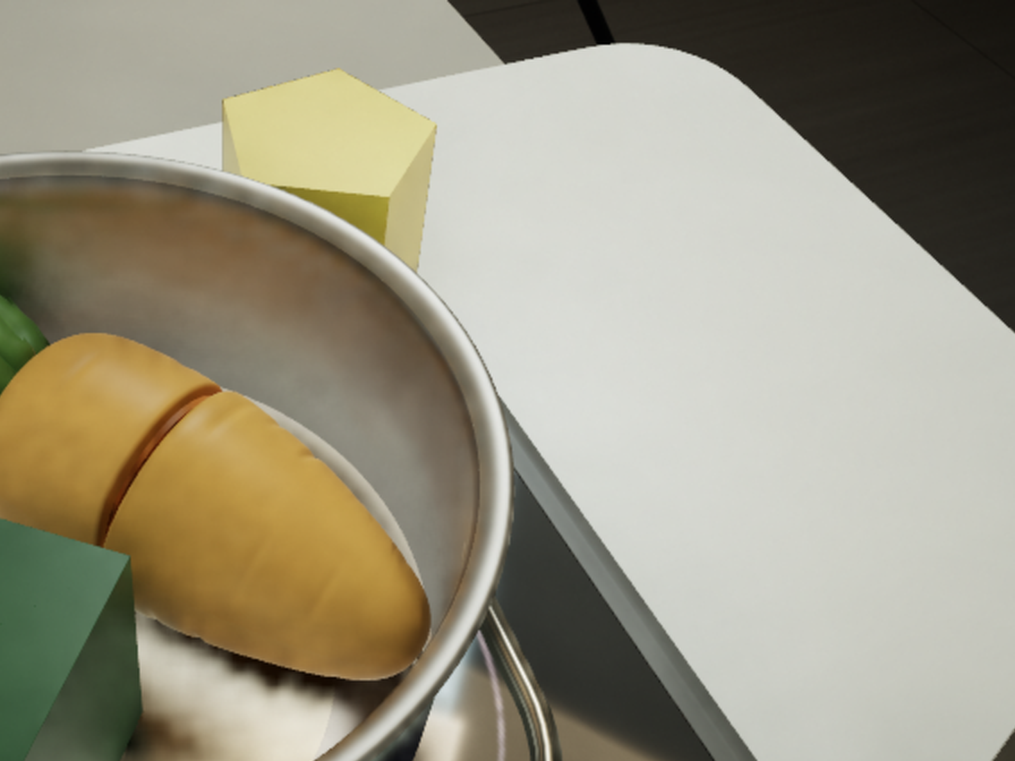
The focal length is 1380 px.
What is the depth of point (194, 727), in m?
0.209
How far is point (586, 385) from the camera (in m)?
0.271
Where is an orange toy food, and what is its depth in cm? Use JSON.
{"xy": [298, 589], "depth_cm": 19.5}
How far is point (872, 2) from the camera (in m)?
1.493
